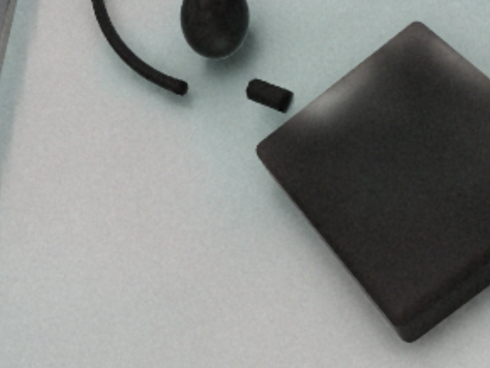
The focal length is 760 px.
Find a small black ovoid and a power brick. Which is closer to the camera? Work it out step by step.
Small black ovoid: at (213, 22), depth ≈ 32.5 cm
Power brick: at (426, 189), depth ≈ 25.8 cm
Depths: 25.8 < 32.5
Closer: power brick
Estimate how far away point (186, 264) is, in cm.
31.4
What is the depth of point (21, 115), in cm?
39.7
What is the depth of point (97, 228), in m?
0.342
